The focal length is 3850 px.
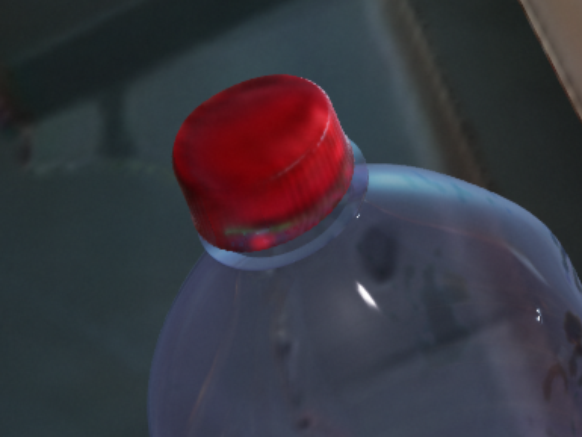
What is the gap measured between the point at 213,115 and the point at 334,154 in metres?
0.026

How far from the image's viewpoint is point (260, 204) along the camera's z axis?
0.696 meters

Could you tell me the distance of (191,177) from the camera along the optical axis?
702mm

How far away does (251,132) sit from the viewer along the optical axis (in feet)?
2.312

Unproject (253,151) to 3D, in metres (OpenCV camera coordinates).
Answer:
(-0.007, -0.012, 0.700)

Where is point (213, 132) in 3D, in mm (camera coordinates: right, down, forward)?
(-14, -16, 709)

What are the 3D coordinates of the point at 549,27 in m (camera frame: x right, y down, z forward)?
(0.055, -0.041, 0.826)

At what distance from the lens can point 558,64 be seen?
830 millimetres

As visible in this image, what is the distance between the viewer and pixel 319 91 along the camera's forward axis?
2.316ft

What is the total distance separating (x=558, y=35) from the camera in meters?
0.827

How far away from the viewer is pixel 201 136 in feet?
2.327

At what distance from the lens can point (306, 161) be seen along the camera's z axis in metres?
0.695

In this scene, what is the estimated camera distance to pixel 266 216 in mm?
698
